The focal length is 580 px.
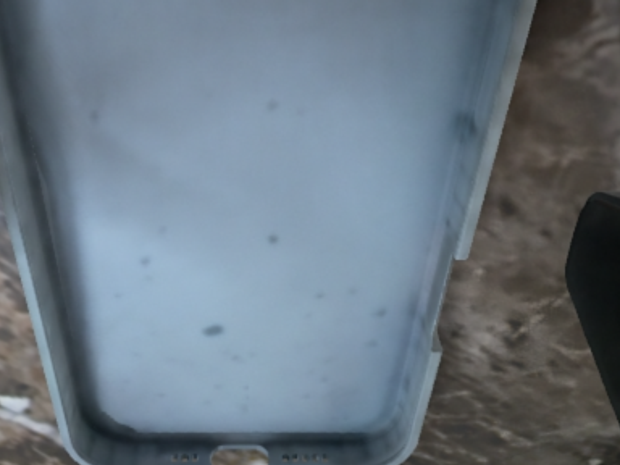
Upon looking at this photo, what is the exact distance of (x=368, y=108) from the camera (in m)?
0.090

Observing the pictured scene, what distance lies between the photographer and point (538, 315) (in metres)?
0.125

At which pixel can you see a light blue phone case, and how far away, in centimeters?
[284, 189], 9.7 centimeters

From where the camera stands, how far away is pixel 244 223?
10.1 centimetres

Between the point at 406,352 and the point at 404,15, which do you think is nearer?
the point at 404,15

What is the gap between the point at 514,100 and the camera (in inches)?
3.81

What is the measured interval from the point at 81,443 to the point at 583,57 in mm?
121

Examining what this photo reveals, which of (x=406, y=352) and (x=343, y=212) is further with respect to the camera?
(x=406, y=352)

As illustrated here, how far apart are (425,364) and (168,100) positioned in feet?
0.229

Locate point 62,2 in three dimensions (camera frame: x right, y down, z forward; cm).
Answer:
(-3.5, -3.2, 7.5)

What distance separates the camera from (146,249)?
10.2cm

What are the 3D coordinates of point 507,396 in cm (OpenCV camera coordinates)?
(4.3, 3.6, 13.8)

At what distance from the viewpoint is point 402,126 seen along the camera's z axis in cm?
9.3

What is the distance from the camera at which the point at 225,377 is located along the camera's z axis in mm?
123

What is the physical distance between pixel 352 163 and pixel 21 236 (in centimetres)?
5.5

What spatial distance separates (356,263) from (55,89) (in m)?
0.060

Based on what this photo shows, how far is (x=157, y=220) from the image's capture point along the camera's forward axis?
98 millimetres
